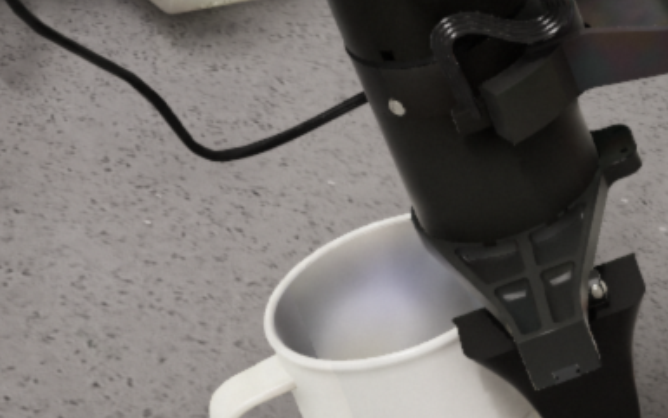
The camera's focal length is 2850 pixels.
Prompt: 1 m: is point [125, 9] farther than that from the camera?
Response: yes

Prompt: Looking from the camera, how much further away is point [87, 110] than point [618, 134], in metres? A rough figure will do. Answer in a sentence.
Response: Point [87, 110] sits deeper in the scene than point [618, 134], by 0.29 m.

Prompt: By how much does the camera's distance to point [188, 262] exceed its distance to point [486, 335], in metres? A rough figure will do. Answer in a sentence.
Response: The distance from the camera to point [188, 262] exceeds that to point [486, 335] by 0.23 m.

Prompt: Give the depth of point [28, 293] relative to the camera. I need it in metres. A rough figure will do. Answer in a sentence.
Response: The distance from the camera to point [28, 293] is 1.02 m.

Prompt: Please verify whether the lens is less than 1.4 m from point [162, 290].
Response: yes

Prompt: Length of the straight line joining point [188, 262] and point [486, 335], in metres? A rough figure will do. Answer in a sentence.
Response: The direct distance between point [188, 262] and point [486, 335] works out to 0.25 m.

